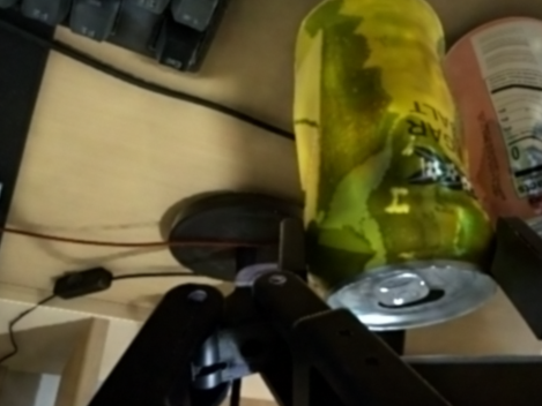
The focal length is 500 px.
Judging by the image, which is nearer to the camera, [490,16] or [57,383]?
[490,16]

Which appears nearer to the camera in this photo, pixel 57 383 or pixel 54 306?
pixel 54 306

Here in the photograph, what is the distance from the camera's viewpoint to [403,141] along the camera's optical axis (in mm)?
138

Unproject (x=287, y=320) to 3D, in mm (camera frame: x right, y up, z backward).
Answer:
(3, -24, -103)

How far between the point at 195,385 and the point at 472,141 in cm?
16.7

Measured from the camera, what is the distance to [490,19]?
25.3 centimetres

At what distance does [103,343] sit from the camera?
524mm

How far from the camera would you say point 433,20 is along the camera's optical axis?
0.185 m

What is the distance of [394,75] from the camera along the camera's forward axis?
0.155 metres

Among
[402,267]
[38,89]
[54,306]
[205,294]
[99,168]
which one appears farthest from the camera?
[54,306]

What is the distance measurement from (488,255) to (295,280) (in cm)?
6.6

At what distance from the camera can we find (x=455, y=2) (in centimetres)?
24.6

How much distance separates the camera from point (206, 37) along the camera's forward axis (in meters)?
0.233

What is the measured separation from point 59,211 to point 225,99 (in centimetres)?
18.6

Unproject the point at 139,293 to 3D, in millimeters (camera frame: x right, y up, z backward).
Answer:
(-137, -94, -526)

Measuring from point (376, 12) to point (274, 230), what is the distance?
236mm

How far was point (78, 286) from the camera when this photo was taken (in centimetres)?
47.2
